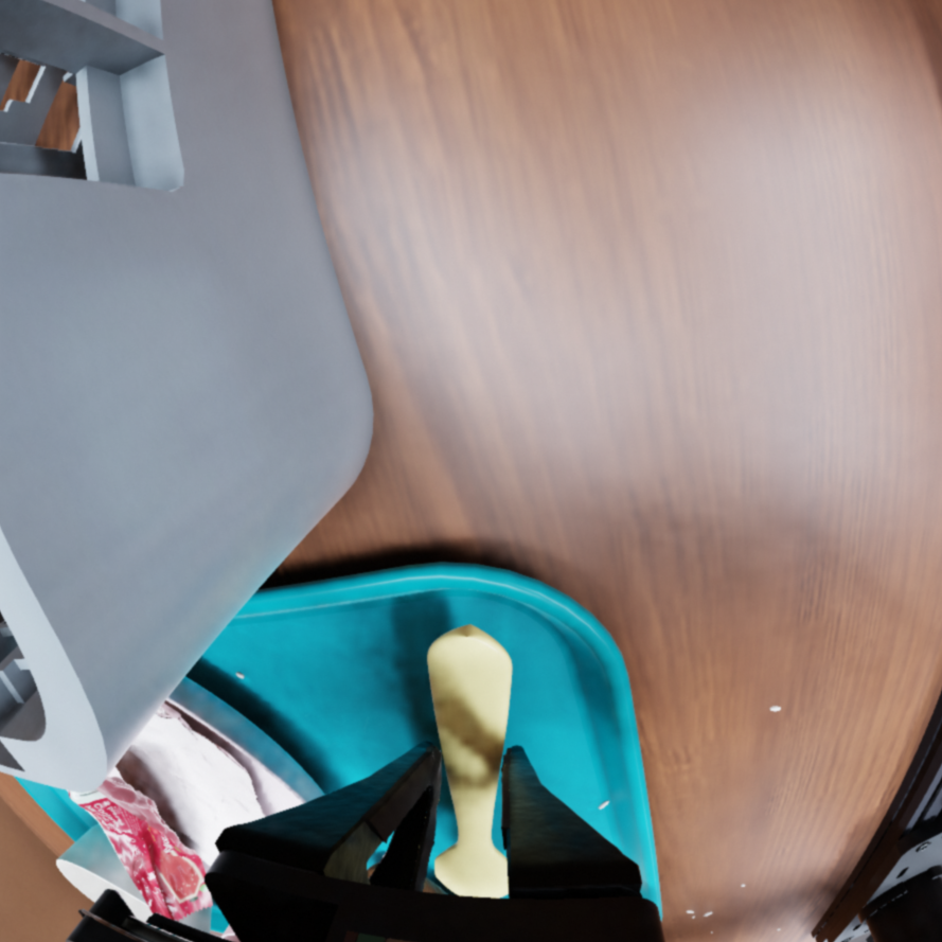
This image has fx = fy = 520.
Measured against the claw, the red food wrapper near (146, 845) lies left.
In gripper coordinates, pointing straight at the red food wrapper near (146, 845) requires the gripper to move down.
